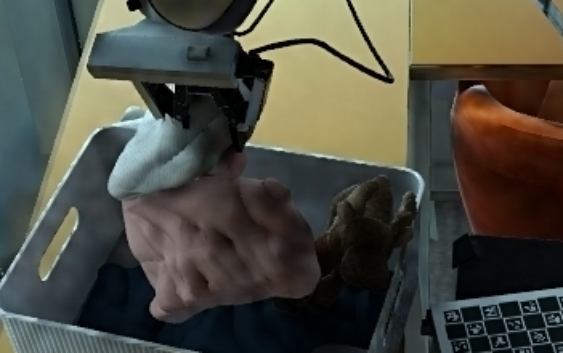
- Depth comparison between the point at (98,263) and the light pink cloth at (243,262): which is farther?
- the point at (98,263)
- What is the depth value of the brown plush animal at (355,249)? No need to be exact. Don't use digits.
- one hundred twenty-six centimetres
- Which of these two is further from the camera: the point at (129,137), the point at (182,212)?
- the point at (129,137)
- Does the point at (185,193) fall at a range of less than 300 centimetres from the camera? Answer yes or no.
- yes
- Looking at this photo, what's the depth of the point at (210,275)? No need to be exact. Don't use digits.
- one hundred twenty-five centimetres
